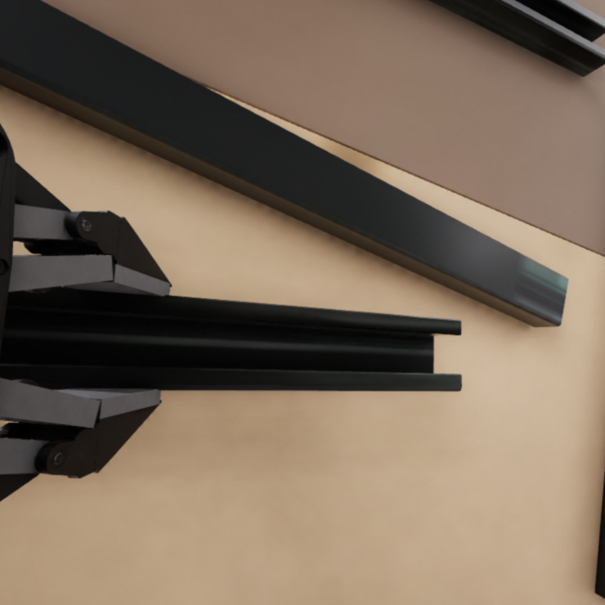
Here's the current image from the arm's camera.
How far does the spot at pixel (400, 118) lie from the point of view of this shot? approx. 0.280 meters
Please report how much more distance separates the camera from the spot at pixel (487, 351) than from the spot at pixel (314, 526). approx. 0.060 meters
How distant is the spot at pixel (574, 47) from the spot at pixel (534, 339)? approx. 0.249 meters
How far from the camera would you say the spot at pixel (429, 566) is? approx. 0.255 meters
Of the two, the spot at pixel (356, 270) and the spot at pixel (574, 47), which one is farther back? the spot at pixel (574, 47)
What depth does the camera see the spot at pixel (534, 339) at? approx. 0.307 meters
I'd like to know the distance between the spot at pixel (314, 526) and the spot at pixel (356, 270). approx. 0.159 meters
what's the real distance the spot at pixel (400, 118) to the spot at pixel (487, 351) approx. 0.182 meters
